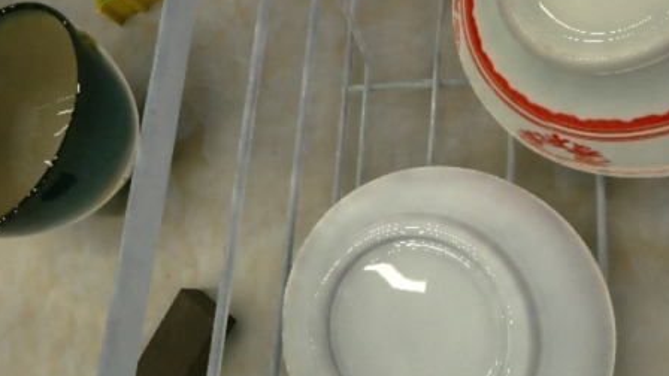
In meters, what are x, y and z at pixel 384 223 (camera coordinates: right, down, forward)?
(0.014, 0.010, 0.121)

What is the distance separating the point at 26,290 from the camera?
289 millimetres

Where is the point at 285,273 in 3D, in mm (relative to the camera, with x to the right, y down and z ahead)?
(-17, 31, 157)

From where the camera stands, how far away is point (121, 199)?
0.276 meters

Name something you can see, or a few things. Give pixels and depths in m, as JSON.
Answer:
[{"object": "white dish rack", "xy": [165, 78], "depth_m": 0.119}]

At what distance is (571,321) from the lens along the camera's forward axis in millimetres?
106

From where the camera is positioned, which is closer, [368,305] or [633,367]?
[368,305]

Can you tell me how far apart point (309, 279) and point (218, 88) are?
17.1 centimetres

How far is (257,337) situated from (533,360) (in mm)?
150

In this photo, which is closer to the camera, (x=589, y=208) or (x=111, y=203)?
(x=589, y=208)

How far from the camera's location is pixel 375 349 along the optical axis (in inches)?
4.57

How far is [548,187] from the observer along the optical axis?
0.183 m

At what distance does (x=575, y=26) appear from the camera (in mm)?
99

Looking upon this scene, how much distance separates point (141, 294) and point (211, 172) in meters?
0.150

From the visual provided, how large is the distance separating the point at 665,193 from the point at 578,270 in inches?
3.42

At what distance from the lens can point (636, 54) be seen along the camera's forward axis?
8.8 cm

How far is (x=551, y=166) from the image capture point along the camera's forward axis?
185 millimetres

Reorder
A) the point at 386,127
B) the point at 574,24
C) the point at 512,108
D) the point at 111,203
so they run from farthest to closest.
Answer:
the point at 111,203, the point at 386,127, the point at 512,108, the point at 574,24
